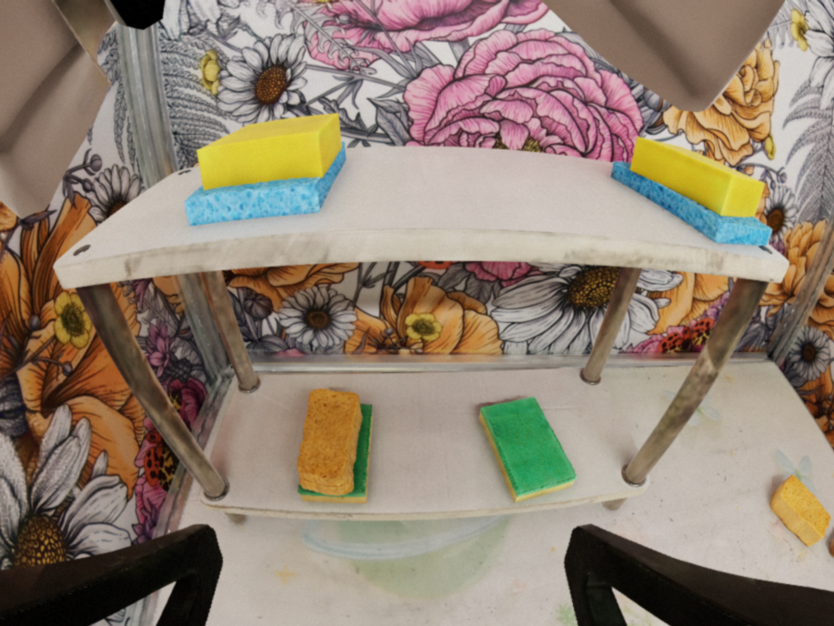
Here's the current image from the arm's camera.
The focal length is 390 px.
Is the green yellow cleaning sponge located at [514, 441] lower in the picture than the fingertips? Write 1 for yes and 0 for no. 0
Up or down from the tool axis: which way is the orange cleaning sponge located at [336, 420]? Down
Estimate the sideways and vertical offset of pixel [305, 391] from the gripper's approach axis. Left 12.7 centimetres / down 8.1 centimetres
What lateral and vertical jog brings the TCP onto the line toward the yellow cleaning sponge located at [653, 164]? Right 17.8 centimetres / up 15.2 centimetres
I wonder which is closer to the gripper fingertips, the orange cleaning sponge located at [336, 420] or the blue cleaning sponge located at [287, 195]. The blue cleaning sponge
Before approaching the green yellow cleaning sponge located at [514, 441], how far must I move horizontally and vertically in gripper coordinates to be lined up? Right 11.5 centimetres / down 10.7 centimetres
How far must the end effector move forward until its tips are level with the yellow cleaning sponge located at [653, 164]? 16.8 centimetres
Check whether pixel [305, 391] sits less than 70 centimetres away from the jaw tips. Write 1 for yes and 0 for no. 1
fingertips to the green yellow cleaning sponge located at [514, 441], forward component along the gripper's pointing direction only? 29.3 centimetres
